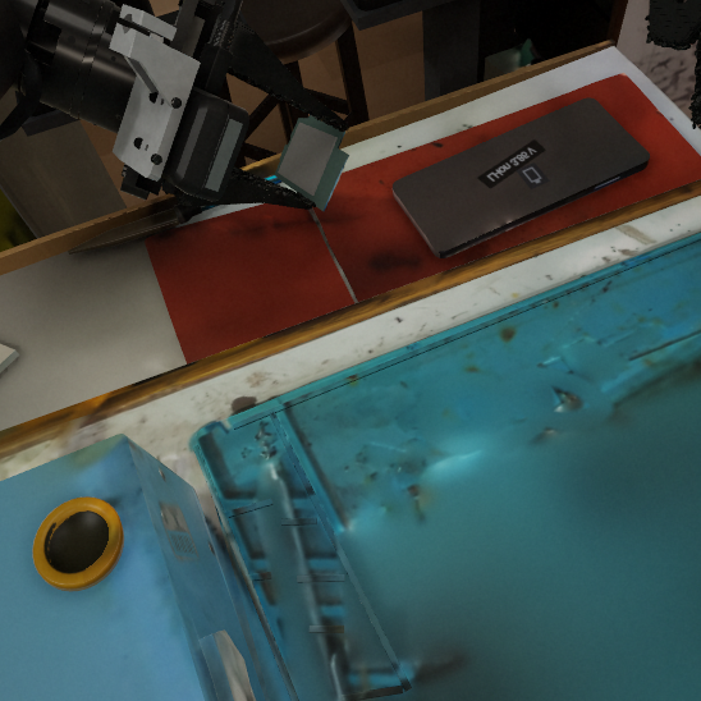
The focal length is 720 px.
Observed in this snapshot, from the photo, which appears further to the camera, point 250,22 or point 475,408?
point 250,22

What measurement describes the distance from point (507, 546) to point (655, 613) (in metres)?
0.067

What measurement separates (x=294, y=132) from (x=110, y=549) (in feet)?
0.929

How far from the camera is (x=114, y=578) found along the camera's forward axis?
0.846ft

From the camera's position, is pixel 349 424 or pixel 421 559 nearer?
pixel 421 559

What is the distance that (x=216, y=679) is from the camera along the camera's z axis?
0.242m

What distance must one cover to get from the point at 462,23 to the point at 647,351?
17.84 inches

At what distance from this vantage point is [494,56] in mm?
1243

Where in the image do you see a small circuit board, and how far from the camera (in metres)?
[317,156], 0.420 metres

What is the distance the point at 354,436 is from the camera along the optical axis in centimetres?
36.7

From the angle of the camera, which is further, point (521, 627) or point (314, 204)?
point (314, 204)

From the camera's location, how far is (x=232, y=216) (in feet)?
1.720

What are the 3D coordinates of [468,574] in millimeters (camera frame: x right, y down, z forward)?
(53, 101, 323)

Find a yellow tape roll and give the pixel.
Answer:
[76, 536]

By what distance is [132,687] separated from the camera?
237 mm

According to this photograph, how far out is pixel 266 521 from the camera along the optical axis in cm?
34.8

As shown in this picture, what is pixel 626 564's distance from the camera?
318 mm

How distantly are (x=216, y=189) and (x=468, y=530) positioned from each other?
191 millimetres

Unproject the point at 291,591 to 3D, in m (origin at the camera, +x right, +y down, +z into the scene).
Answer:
(-0.027, 0.111, 0.328)
